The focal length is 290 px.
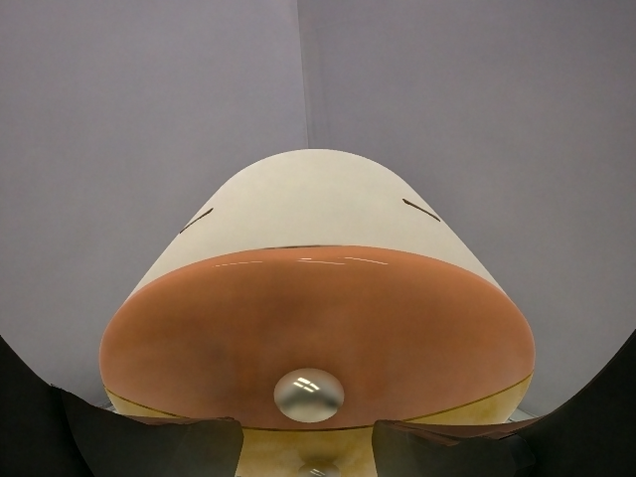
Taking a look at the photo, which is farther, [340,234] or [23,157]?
[23,157]

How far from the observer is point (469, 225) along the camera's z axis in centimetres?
26.6

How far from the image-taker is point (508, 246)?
0.784 feet

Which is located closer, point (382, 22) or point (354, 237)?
point (354, 237)

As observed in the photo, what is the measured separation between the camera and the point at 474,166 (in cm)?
24.3

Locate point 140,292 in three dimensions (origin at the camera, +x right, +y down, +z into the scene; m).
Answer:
(-0.059, 0.018, 0.084)

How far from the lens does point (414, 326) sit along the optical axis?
0.268 feet

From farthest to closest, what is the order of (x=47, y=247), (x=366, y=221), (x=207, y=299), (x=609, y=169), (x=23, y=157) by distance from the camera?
1. (x=47, y=247)
2. (x=23, y=157)
3. (x=609, y=169)
4. (x=366, y=221)
5. (x=207, y=299)

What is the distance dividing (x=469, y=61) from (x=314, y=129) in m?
0.23

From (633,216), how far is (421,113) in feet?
0.74

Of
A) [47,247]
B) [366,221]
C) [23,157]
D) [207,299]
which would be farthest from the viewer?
[47,247]

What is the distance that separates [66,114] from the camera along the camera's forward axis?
195mm

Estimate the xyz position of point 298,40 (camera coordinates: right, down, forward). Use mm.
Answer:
(-27, -275, 342)

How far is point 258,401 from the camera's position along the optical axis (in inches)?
3.65

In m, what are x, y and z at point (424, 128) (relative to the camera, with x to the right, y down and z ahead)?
(0.108, -0.111, 0.270)

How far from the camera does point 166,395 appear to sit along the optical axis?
0.10 metres

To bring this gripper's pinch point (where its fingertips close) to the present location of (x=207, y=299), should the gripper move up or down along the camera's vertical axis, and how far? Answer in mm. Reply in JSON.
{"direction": "up", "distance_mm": 41}

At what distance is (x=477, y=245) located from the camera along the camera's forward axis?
26.5 centimetres

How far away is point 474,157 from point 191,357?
26.9cm

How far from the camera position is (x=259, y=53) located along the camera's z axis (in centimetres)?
31.4

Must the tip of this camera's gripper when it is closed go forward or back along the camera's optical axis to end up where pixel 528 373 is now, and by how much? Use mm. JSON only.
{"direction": "forward", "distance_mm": 23}

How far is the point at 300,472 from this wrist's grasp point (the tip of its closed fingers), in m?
0.06

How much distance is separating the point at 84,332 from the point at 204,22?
39.1 centimetres

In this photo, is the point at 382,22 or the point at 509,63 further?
the point at 382,22

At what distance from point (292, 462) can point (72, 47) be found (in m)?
0.38

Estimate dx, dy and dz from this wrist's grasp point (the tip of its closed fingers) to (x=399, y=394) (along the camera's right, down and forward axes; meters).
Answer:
(0.033, -0.003, 0.010)

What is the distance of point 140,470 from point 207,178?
0.33 m
